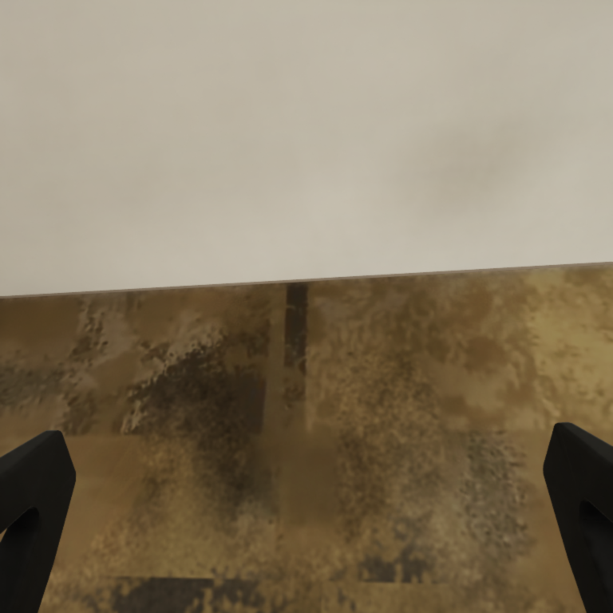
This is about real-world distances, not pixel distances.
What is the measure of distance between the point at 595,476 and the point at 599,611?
2.4 centimetres

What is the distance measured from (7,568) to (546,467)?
0.105 m

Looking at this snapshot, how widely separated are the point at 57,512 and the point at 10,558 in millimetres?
12

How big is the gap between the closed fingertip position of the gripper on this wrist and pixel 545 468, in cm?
5.0

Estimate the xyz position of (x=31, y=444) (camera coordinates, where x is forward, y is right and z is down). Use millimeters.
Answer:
(99, -51, 26)

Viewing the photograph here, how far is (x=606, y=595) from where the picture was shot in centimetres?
8.9

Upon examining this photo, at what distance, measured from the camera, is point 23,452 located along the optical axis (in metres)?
0.095

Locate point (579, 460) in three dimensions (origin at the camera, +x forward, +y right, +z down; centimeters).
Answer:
(9.6, 5.0, 2.8)

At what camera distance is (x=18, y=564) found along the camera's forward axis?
3.71 inches

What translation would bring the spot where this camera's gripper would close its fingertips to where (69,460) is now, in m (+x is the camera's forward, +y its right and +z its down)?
(0.001, -0.050, 0.003)

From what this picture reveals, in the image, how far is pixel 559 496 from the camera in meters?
0.104

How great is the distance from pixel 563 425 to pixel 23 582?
104 mm

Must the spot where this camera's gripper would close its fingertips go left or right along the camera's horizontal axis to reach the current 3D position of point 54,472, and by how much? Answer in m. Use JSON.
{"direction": "left", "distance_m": 0.050}

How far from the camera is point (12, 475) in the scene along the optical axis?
90 mm

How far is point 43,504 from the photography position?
100 mm

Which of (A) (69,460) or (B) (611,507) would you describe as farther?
(A) (69,460)

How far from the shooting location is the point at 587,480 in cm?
9.3

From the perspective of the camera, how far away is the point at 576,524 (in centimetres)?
9.8

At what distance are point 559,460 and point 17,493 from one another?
10.1cm

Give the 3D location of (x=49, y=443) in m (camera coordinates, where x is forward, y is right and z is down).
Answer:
(0.102, -0.050, 0.026)

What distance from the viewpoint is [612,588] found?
89 mm
